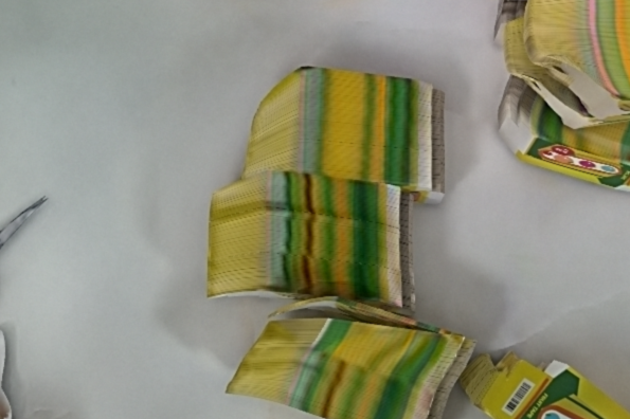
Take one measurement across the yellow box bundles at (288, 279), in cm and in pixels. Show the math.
Physical size: about 18.4 cm
Opposite edges: (207, 272), (413, 290)
Apparent size = sqrt((413 - 207)^2 + (290 - 272)^2) = 207 px
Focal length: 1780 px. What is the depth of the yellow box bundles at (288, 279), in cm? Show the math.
Depth = focal length * physical size / apparent size = 1780 * 18.4 / 207 = 158.2 cm
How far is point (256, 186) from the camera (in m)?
1.58
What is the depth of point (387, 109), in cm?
162.1
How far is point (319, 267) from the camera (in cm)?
156.9
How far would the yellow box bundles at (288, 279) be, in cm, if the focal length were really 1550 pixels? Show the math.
Depth = focal length * physical size / apparent size = 1550 * 18.4 / 207 = 137.8 cm
